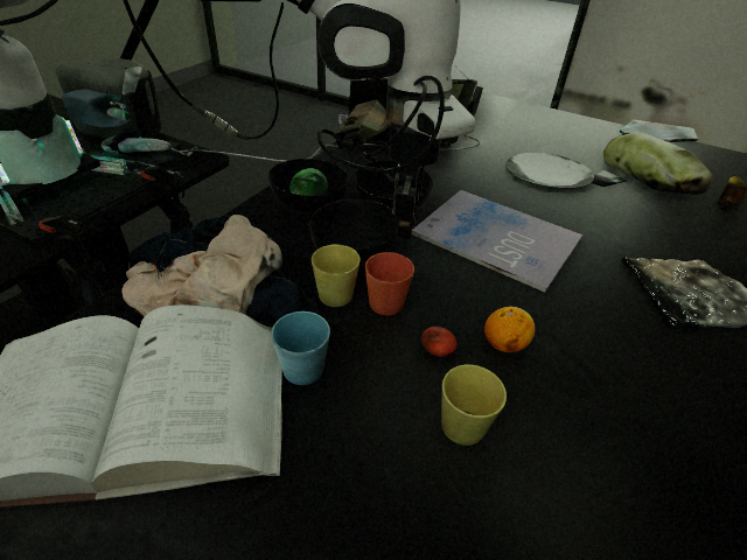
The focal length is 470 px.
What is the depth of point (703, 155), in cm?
132.6
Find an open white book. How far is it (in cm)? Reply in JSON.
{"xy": [173, 425], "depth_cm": 54.7}
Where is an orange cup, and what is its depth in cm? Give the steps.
Pixel: (388, 273)
Edges: (389, 252), (389, 314)
Size in the image = 314 - 252 = 62 px
Real size ≈ 10.2 cm
Distance from the camera = focal length × real size / size in the image = 470 × 10.2 / 62 = 77.3 cm
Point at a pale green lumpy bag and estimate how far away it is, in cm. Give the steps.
Pixel: (662, 173)
Edges: (608, 143), (709, 186)
Size in the image = √((709 - 608)² + (186 - 143)²) = 110 px
Real size ≈ 25.4 cm
Distance from the camera = focal length × real size / size in the image = 470 × 25.4 / 110 = 108.5 cm
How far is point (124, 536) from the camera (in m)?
0.504
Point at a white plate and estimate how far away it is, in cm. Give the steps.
Pixel: (547, 165)
Edges: (506, 163), (594, 177)
Size in the image = √((594 - 506)² + (177 - 163)²) = 89 px
Real size ≈ 21.3 cm
Distance from the camera = focal length × real size / size in the image = 470 × 21.3 / 89 = 112.5 cm
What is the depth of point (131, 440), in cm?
52.8
